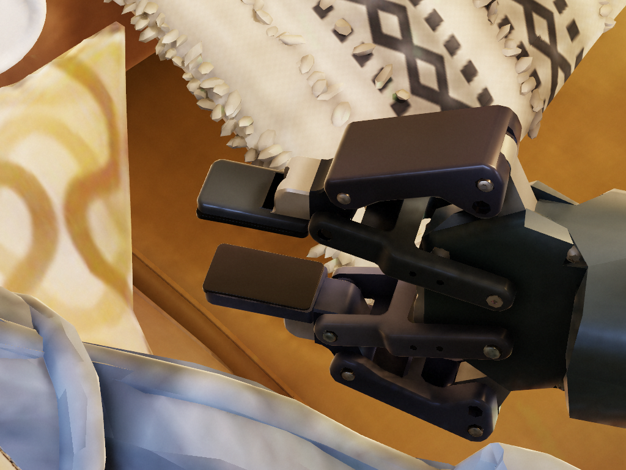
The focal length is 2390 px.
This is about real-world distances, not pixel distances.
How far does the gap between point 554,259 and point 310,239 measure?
130.8 centimetres

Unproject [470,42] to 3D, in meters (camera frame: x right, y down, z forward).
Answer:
(0.131, -0.159, 1.984)

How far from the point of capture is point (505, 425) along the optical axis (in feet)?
6.296

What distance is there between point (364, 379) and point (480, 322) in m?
0.054

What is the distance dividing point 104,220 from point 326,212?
1082 millimetres

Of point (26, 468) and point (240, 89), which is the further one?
point (240, 89)

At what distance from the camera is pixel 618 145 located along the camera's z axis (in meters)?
2.111

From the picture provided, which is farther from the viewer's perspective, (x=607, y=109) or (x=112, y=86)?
(x=607, y=109)

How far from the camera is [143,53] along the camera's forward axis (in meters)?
2.115

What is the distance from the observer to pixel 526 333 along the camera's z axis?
77.0cm

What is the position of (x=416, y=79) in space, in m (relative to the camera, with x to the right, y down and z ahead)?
(0.084, -0.127, 1.949)

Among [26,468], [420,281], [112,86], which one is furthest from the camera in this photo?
[112,86]

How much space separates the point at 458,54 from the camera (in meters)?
1.974

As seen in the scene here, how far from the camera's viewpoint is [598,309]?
73.0 cm

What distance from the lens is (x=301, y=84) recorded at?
1.917 m

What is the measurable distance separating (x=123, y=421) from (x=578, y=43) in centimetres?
152.7

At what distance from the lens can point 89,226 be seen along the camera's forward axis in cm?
182.0

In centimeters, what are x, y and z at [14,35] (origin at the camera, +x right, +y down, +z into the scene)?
(-10.3, -6.9, 82.9)

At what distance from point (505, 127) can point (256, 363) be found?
1.267 meters

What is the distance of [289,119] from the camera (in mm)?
1911

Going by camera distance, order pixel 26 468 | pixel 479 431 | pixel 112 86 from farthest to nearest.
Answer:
pixel 112 86 → pixel 479 431 → pixel 26 468

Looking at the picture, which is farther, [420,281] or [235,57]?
[235,57]

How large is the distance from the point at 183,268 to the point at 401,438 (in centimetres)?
25.8
